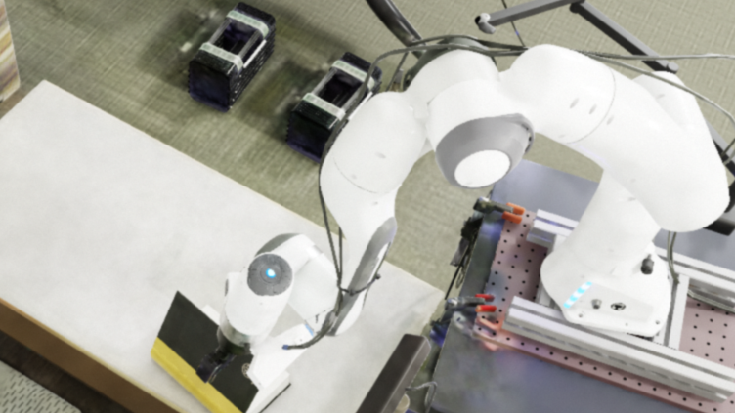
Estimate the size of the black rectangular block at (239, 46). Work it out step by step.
Real span ≈ 35.2 cm
Edge pixels: (197, 101), (266, 12)
Span in the image = √((266 - 197)² + (101 - 12)²) = 113 px
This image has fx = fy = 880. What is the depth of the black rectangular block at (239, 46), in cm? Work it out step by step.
Distance = focal length × real span / span in the image = 880 × 35.2 / 113 = 274.1 cm
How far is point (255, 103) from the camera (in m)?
2.783
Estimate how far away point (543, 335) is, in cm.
150.6
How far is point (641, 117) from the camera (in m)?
1.130
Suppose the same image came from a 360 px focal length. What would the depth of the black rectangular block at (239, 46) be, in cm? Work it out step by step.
Distance = focal length × real span / span in the image = 360 × 35.2 / 113 = 112.1 cm
